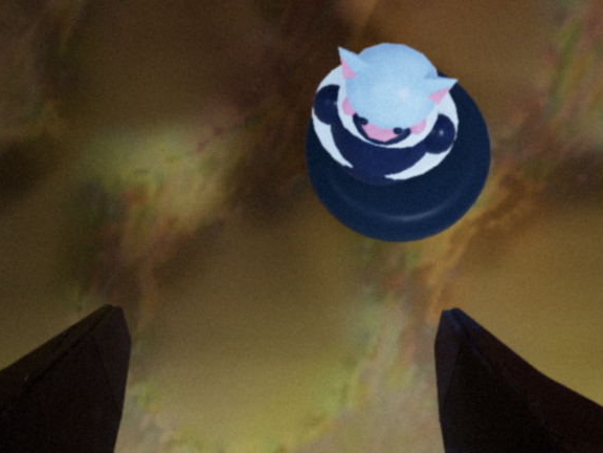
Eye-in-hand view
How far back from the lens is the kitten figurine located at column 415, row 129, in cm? 18.2
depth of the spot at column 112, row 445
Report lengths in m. 0.141
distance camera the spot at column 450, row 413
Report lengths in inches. 5.4
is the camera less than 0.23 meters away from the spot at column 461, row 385 yes
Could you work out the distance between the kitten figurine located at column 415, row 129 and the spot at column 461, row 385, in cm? 6.9
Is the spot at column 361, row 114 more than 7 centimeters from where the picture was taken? yes
